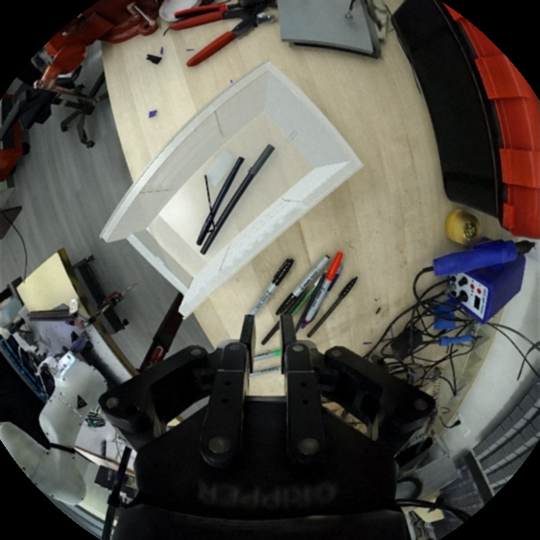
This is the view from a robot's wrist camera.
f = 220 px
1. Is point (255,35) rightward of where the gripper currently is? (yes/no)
No
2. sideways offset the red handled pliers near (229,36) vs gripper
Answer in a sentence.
Laterally, the red handled pliers near (229,36) lie away from the gripper tips by 5.9 centimetres to the left.
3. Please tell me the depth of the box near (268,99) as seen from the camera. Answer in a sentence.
The box near (268,99) lies at roughly 21.1 centimetres from the camera.
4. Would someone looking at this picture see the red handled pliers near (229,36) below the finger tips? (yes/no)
No.
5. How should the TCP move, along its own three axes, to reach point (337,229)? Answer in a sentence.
In gripper coordinates, the offset from the fingertips to point (337,229) is 11.0 centimetres to the right, 5.6 centimetres up and 20.7 centimetres forward.
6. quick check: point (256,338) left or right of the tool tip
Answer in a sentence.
To center on point (256,338), the arm must translate left.
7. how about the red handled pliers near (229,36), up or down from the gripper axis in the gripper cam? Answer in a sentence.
Seen from the hand camera, aiming at the red handled pliers near (229,36) calls for a shift up.
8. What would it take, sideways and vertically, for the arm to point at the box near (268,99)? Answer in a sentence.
The planar move that aligns the end effector with the box near (268,99) is 0.0 centimetres to the right and 22.3 centimetres up.
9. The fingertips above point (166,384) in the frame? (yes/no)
Yes.
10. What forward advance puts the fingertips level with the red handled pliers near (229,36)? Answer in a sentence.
The red handled pliers near (229,36) lie ahead of the gripper tips, along the gripper axis, by 14.1 centimetres.
